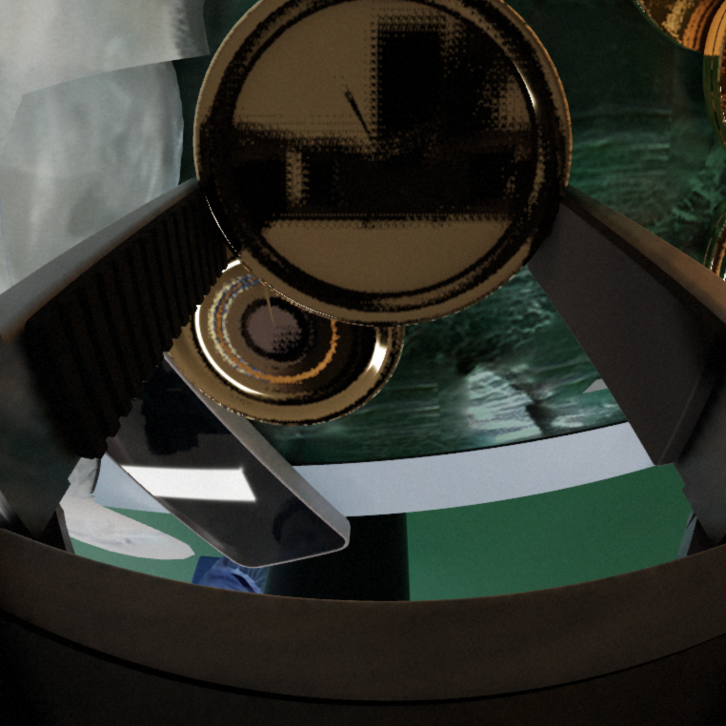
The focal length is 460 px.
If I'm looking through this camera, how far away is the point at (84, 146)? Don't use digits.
nine centimetres
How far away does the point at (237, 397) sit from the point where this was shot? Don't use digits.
fourteen centimetres
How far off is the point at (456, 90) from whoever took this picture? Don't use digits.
seven centimetres
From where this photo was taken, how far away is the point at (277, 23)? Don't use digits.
six centimetres
